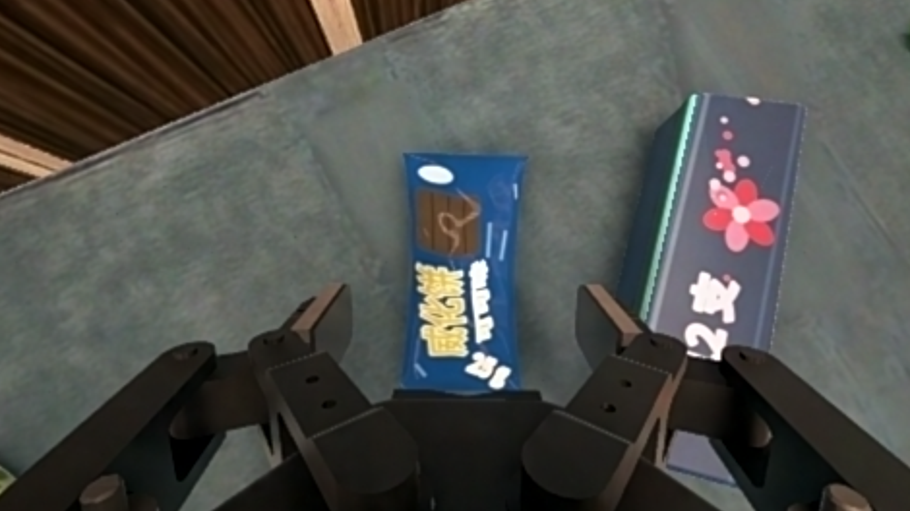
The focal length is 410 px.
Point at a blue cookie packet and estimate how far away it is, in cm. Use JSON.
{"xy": [446, 271], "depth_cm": 17.4}
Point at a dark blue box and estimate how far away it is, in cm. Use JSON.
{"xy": [653, 169], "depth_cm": 20.7}
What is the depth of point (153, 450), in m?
0.077
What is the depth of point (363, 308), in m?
0.206
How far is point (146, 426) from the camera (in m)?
0.075
